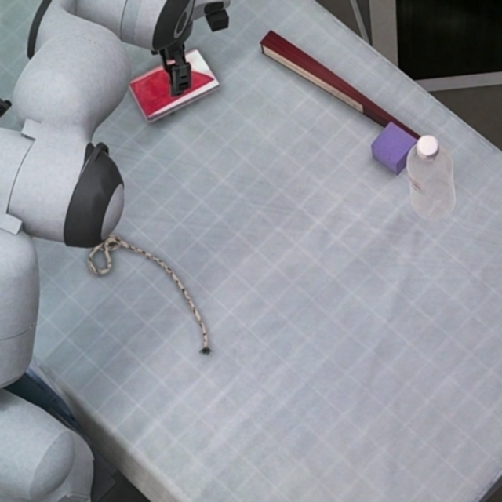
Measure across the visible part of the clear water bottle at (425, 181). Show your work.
Actual size ~ 6.3 cm
Endpoints: (409, 183), (453, 179)
Size in the image = sqrt((453 - 409)**2 + (183 - 179)**2) = 44 px
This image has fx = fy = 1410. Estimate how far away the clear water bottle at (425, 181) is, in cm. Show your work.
Distance from the camera = focal length * actual size / size in the image = 1410 * 6.3 / 44 = 201.9 cm
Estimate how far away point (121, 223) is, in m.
2.156
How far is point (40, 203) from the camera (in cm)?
154.5
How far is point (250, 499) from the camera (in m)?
2.017
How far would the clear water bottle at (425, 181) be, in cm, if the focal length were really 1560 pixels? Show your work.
Distance from the camera = focal length * actual size / size in the image = 1560 * 6.3 / 44 = 223.4 cm
